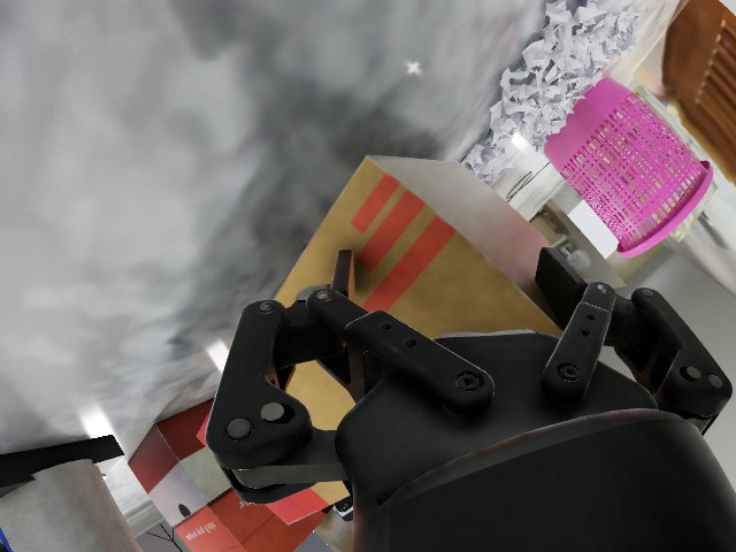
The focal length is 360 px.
Q1. Am I right that point <128, 39> is closer to the camera than the paper scrap at <621, 28>, or not? Reply YES or NO.
A1. YES

Q2. Where along the depth axis is the pink plastic waste basket at <584, 117>, counting from the camera? In inches, please.
A2. 23.5 in

Q3. Has point <508, 429> got more than 2 in of space between it and the camera? Reply YES or NO.
A3. YES

Q4. between point <457, 529> and point <92, 399> which is further from camera
A4. point <92, 399>

Q5. whether point <130, 228> is farther from the viewer than point <367, 360>
Reply YES or NO.
A5. YES

Q6. Point <234, 22> closer than 2 in to the lens? Reply YES or NO.
A6. NO

Q7. What is the direct line distance between the pink plastic waste basket at <584, 117> and point <508, 429>? In inches, please.
A7. 29.8 in

